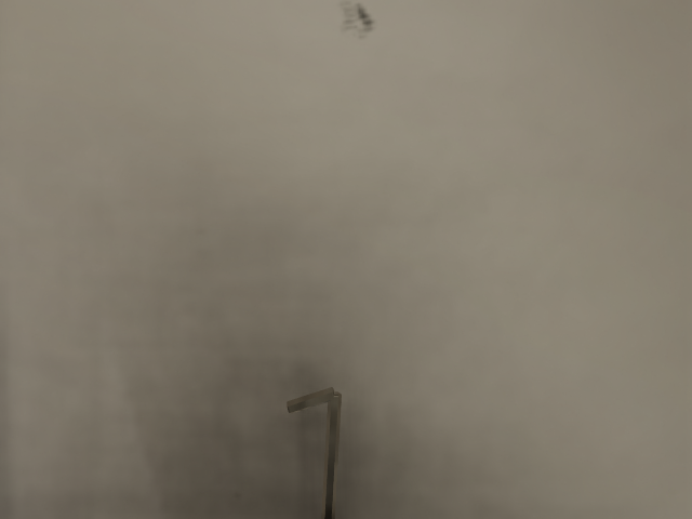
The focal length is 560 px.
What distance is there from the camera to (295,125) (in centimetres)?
13.3

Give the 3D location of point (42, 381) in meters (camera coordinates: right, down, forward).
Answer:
(-0.075, 0.030, 0.137)

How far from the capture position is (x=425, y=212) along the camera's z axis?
135mm

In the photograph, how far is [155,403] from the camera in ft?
0.450

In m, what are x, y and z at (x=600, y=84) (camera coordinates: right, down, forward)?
(0.061, -0.042, 0.133)

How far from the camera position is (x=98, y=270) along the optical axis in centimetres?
13.5

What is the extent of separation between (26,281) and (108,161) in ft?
0.117

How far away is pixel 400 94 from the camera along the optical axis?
5.24 inches

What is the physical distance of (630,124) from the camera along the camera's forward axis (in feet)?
0.440

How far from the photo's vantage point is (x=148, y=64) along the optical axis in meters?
0.132

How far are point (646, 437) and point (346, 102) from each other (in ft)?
0.365

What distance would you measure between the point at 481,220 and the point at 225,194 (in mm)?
62

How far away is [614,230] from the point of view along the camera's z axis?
13.6 centimetres

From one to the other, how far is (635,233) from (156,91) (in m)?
0.121
